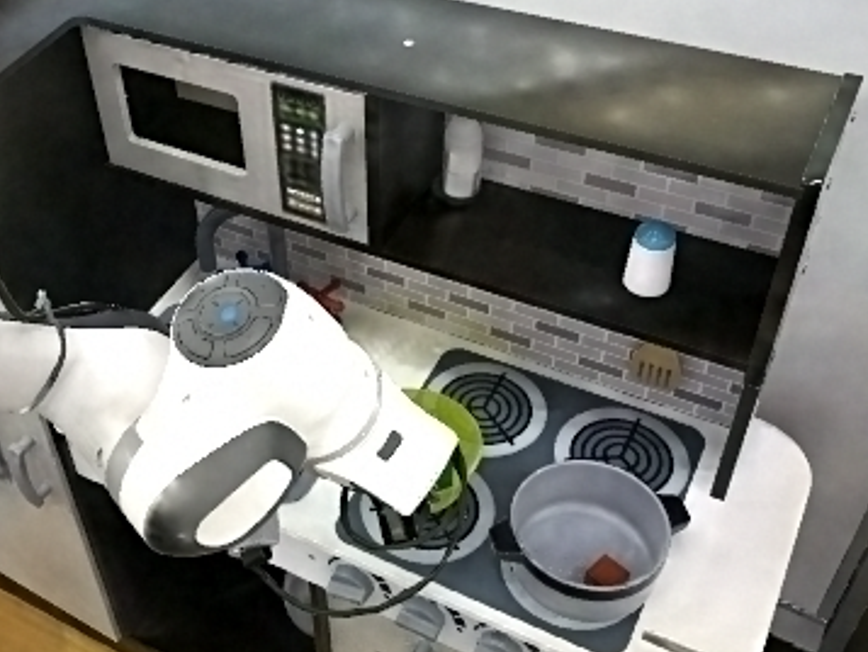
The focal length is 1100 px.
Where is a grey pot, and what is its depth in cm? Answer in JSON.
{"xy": [587, 495], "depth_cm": 94.8}
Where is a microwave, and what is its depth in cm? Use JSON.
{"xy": [232, 130], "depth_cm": 93.8}
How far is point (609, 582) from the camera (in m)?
0.875
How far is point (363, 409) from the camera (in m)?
0.707
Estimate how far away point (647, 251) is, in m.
0.823
